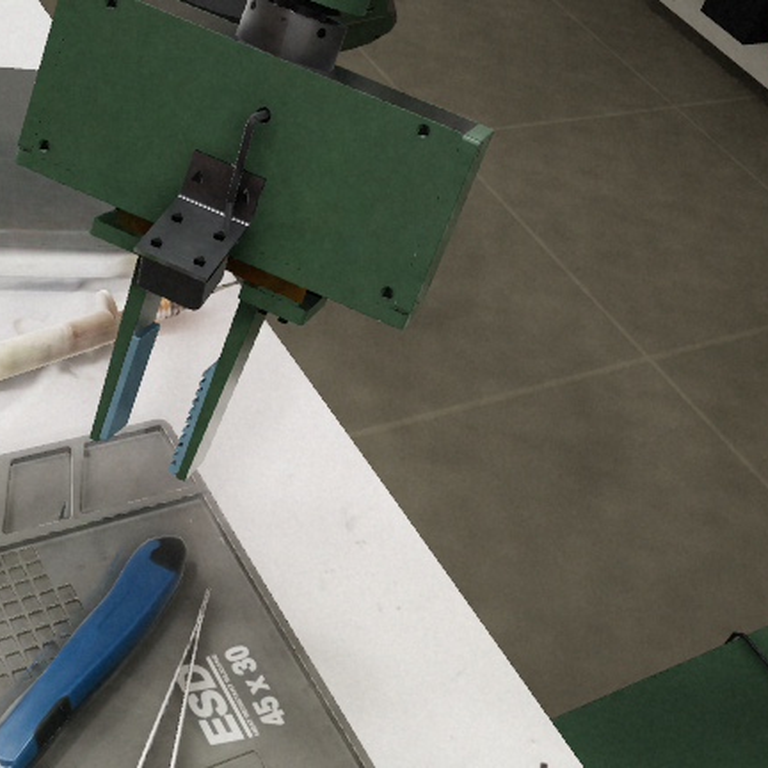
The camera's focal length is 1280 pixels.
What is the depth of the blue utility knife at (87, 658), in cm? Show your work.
Real size: about 2.3 cm
Opposite edges: (66, 641), (109, 677)
Size in pixels = sqrt((109 - 66)^2 + (677 - 641)^2) = 56 px
Depth = focal length * real size / size in pixels = 1280 * 2.3 / 56 = 52.6 cm
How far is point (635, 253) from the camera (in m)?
2.182
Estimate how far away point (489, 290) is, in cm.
200.9
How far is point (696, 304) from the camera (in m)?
2.114
